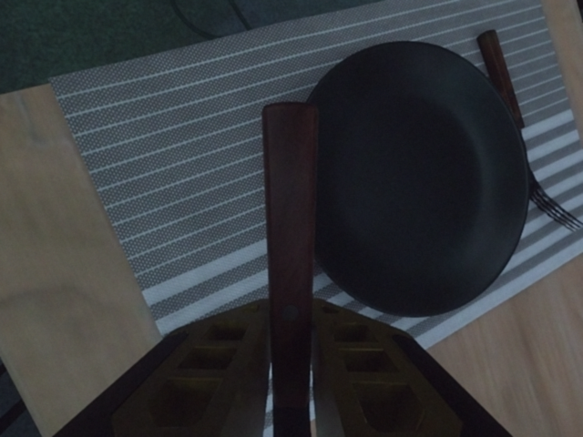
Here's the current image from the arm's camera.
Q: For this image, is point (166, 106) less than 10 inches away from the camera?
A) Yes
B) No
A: A)
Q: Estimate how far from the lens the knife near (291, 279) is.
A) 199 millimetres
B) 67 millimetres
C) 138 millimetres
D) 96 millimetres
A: B)
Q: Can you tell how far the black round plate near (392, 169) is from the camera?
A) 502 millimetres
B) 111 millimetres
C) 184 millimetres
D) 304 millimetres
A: C)
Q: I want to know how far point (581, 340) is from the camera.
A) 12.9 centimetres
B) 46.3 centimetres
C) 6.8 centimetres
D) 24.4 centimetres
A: D)
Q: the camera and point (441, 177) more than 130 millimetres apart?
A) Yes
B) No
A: A)
